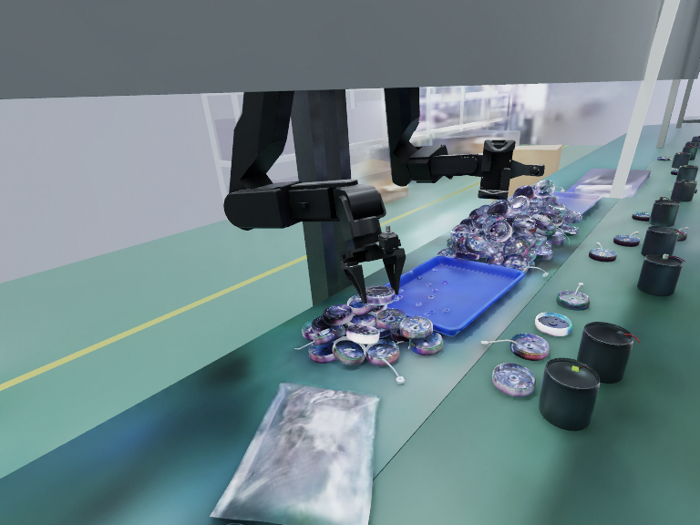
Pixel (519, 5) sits 0.489 m from the camera.
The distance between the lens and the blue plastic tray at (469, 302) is 0.845 m.
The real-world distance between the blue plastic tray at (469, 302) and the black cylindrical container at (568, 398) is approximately 0.367 m.
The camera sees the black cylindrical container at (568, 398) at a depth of 0.490 m.
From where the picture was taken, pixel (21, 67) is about 0.157 m away.
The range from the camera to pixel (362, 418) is 0.545 m.
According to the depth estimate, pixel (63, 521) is 0.455 m from the camera.
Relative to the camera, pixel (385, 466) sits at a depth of 0.478 m.
